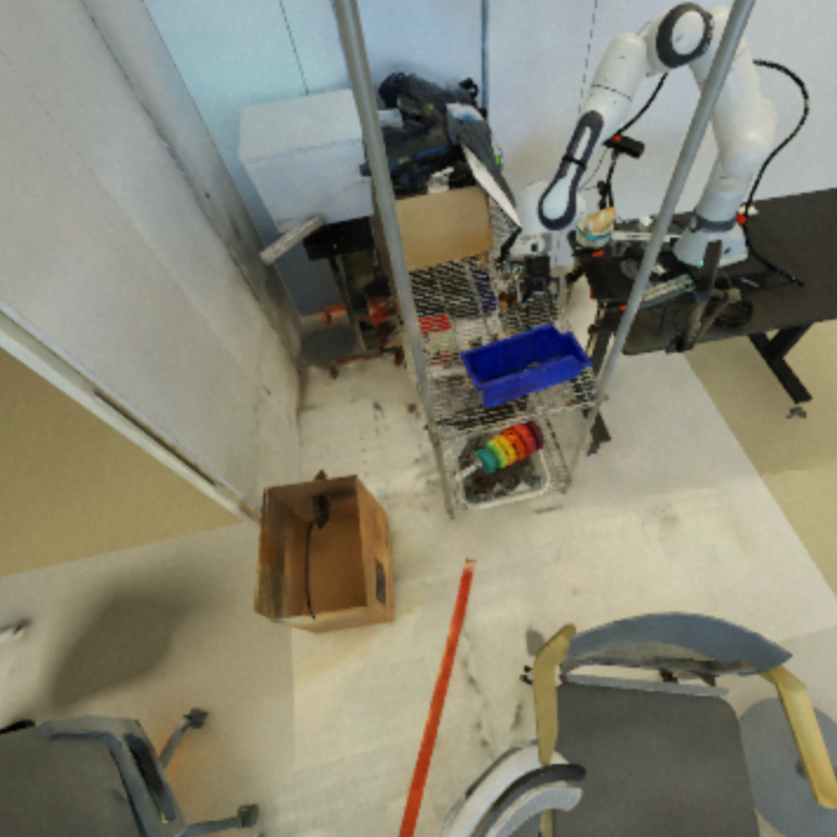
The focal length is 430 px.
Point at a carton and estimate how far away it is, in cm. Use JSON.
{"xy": [335, 588], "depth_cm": 160.4}
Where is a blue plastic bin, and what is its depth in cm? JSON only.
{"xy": [504, 360], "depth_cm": 130.0}
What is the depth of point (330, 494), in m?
1.555
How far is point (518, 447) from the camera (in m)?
1.627
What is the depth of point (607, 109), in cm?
102.8
